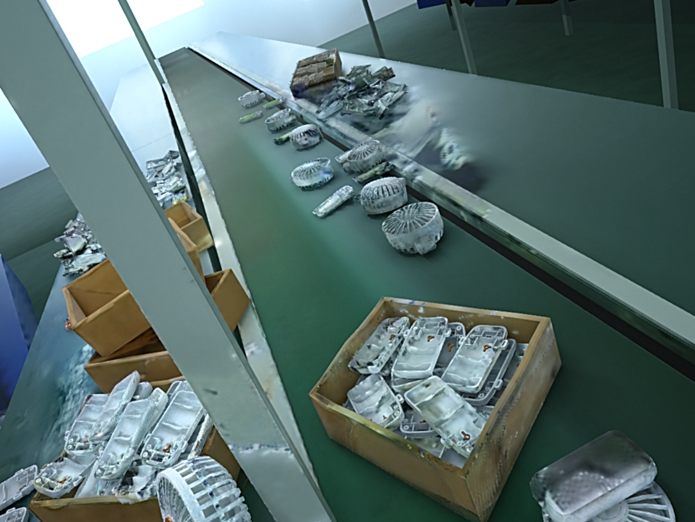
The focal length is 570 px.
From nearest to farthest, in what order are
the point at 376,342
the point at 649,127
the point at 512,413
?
the point at 512,413
the point at 376,342
the point at 649,127

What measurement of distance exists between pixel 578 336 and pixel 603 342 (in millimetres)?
27

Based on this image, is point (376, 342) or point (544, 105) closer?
point (376, 342)

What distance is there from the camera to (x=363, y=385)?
2.082 ft

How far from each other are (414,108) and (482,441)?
1.173m

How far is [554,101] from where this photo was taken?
121.6 cm

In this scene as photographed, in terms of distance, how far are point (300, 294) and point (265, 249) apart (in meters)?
0.216

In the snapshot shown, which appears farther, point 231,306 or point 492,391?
point 231,306

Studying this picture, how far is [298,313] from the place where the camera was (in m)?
0.862

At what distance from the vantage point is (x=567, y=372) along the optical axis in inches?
23.40

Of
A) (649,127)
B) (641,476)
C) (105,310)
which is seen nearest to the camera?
(641,476)

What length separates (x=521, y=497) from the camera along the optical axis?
498 mm

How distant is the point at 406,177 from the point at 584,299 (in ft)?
1.714

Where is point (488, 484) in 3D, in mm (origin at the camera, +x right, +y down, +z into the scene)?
(118, 187, 487)

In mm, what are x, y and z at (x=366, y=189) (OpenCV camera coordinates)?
(34, -130, 1036)

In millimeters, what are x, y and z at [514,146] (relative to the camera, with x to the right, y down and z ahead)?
(317, -217, 1095)

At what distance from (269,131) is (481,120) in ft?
2.633

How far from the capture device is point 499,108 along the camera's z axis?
4.235ft

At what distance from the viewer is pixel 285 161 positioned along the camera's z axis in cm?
151.1

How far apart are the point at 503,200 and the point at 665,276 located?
0.316 meters

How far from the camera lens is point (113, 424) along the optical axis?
63.9 cm

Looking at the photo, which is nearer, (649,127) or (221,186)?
(649,127)

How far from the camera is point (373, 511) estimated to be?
0.534 m
